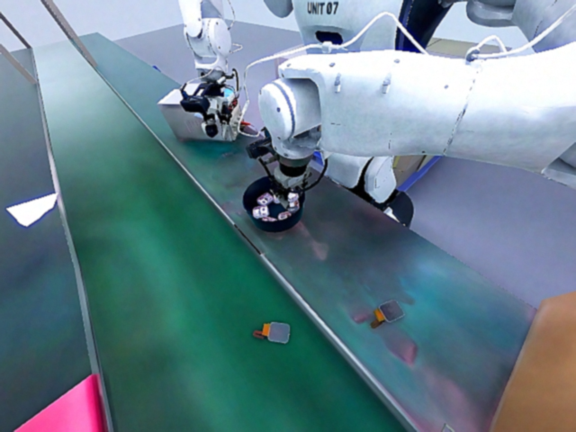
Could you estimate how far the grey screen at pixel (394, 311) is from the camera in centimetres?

42.2 cm

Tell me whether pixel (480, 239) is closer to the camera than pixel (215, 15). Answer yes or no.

No

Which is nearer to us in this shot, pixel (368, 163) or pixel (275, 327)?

Pixel (275, 327)

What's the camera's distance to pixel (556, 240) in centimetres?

130.5 cm

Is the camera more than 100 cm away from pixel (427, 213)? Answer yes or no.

Yes

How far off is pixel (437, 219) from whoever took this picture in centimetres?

147.2 cm

